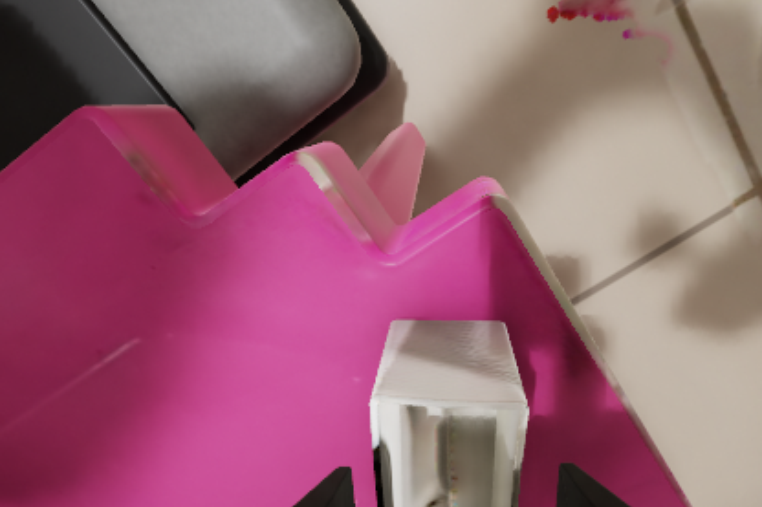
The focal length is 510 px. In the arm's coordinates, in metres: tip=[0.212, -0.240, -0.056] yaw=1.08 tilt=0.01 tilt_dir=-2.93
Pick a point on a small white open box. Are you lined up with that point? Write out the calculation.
Small white open box: pixel (438, 471)
Spot straight below the gripper: (452, 397)
Offset right in the picture ~ -0.005 m
Offset up in the picture ~ -0.027 m
Picture right, in the arm's axes = (cos(yaw), sin(yaw)) = (cos(1.08), sin(1.08)) = (0.471, 0.882)
Picture up, in the arm's axes = (-sin(yaw), cos(yaw)) = (-0.882, 0.471)
Move = offset right * picture right + offset up * picture up = -0.005 * (0.471, 0.882) + (-0.027) * (-0.882, 0.471) = (0.021, -0.017) m
New position = tip + move = (0.212, -0.240) + (0.021, -0.017) = (0.233, -0.257) m
Distance to move = sqrt(0.021**2 + (-0.017)**2) = 0.027 m
Lined up (within 0.02 m)? 0.027 >= 0.02, so no
